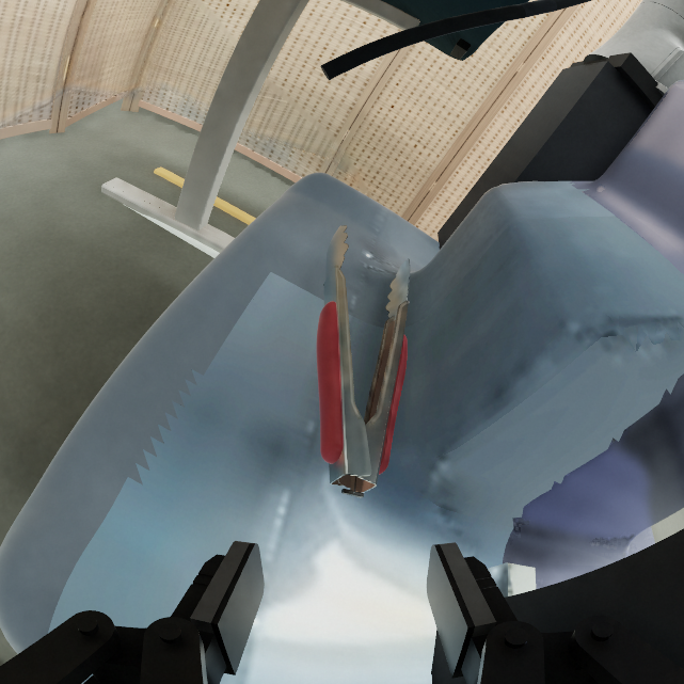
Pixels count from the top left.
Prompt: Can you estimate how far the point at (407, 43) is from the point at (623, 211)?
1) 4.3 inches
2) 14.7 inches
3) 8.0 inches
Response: 3) 8.0 inches

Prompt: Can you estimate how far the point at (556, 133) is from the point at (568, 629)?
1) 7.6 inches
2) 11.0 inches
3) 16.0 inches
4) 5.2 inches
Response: 3) 16.0 inches

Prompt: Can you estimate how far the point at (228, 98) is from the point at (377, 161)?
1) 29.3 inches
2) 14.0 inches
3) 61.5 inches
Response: 1) 29.3 inches

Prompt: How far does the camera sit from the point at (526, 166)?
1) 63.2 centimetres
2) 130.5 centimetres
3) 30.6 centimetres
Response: 3) 30.6 centimetres

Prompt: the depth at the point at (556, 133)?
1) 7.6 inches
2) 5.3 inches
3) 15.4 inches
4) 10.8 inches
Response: 4) 10.8 inches

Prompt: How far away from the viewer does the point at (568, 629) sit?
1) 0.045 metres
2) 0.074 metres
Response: 2) 0.074 metres

